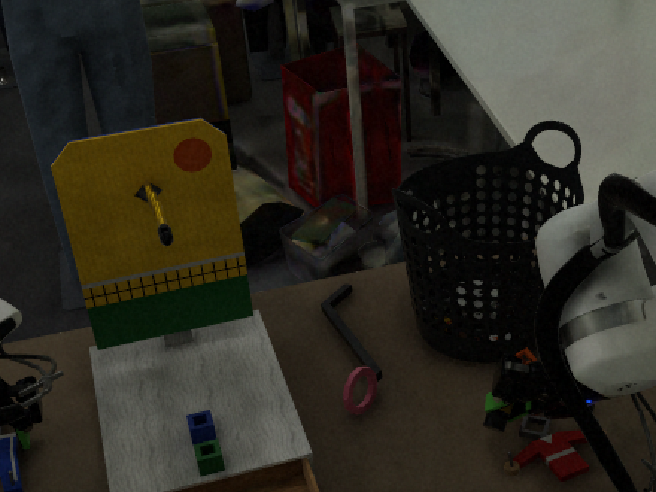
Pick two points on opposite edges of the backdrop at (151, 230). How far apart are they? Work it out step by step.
Actual size ≈ 20.1 cm
Opposite edges: (71, 248), (238, 211)
Size in the image = √((238 − 71)² + (248 − 211)²) = 171 px
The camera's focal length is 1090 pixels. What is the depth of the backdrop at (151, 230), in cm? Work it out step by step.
Distance from the camera = focal length × actual size ÷ size in the image = 1090 × 20.1 ÷ 171 = 128.1 cm
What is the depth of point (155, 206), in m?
1.07
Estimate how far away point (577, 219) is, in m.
1.00
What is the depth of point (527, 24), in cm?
243.7
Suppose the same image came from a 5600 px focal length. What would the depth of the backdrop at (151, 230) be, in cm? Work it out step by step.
Distance from the camera = focal length × actual size ÷ size in the image = 5600 × 20.1 ÷ 171 = 658.2 cm
